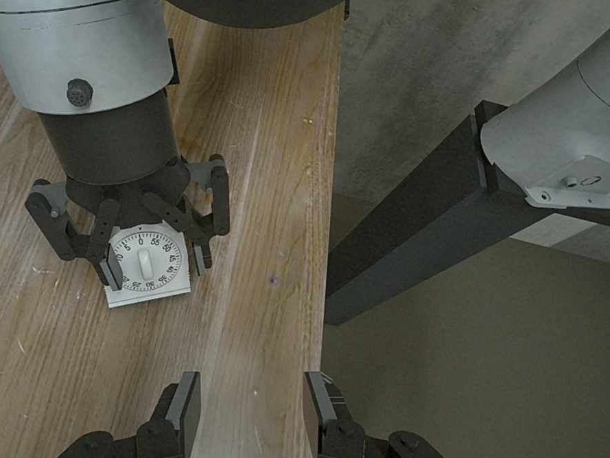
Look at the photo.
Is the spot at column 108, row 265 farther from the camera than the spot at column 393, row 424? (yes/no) no
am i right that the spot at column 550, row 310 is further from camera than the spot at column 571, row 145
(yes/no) yes
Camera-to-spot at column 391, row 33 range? approximately 39.8 inches
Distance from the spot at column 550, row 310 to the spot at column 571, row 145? approximately 55.1 inches
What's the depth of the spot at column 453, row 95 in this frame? approximately 45.9 inches
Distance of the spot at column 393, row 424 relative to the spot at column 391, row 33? approximately 45.2 inches
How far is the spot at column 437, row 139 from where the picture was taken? approximately 52.1 inches
